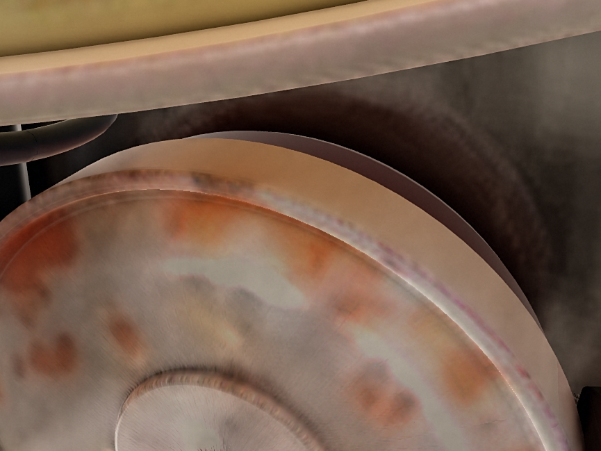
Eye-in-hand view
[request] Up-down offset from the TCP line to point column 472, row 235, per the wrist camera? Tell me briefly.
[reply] Roughly 2.3 centimeters up.
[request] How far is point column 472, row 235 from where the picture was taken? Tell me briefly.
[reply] 11.0 centimeters or so.
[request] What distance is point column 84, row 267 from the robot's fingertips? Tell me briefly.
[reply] 3.9 centimeters, roughly.
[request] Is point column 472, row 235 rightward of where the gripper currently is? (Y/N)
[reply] Y.
